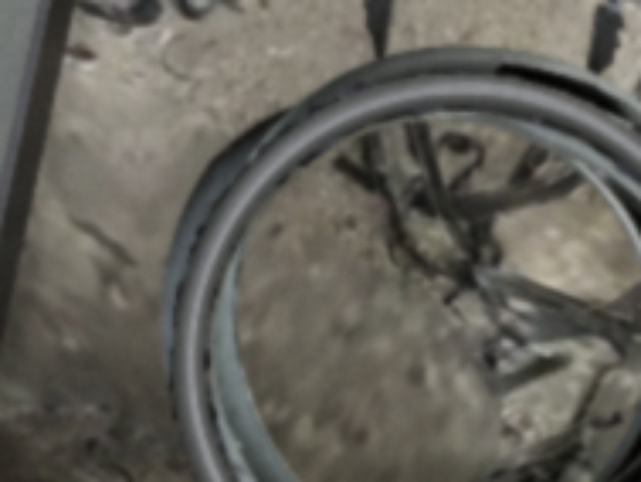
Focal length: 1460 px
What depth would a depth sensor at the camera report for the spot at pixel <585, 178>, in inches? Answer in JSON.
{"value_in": 32.1}

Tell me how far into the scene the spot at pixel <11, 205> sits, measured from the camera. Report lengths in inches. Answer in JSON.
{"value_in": 29.9}

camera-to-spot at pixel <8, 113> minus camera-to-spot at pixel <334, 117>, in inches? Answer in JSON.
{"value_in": 4.0}

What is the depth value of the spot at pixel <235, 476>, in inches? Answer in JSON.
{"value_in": 25.3}

